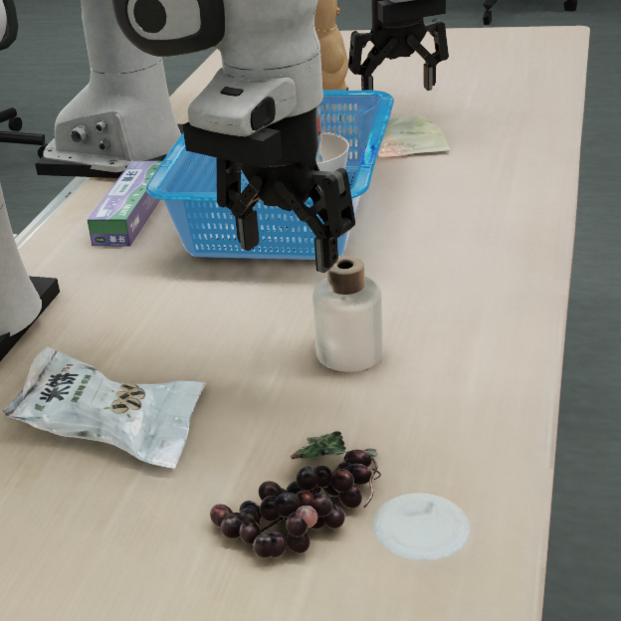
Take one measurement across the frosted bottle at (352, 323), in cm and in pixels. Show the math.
Physical size ≈ 6.8 cm
Opposite edges: (314, 325), (381, 323)
Size in pixels = √((381 - 314)² + (325 - 323)²) = 67 px
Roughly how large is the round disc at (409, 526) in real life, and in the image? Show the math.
Physical size ≈ 7.9 cm
Opposite edges: (372, 526), (469, 526)
Size in pixels = 469 - 372 = 97 px
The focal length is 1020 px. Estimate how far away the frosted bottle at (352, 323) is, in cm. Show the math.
Distance from the camera = focal length · physical size / size in pixels = 1020 · 6.8 / 67 = 103.5 cm
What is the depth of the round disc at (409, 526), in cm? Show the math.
Distance from the camera = focal length · physical size / size in pixels = 1020 · 7.9 / 97 = 83.1 cm
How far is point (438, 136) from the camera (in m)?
1.503
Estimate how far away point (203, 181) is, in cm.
139.7
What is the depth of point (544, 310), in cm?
110.3
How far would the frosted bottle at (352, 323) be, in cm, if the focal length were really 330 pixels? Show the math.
Distance from the camera = focal length · physical size / size in pixels = 330 · 6.8 / 67 = 33.5 cm
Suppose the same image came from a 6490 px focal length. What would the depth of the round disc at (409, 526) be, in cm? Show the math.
Distance from the camera = focal length · physical size / size in pixels = 6490 · 7.9 / 97 = 528.6 cm
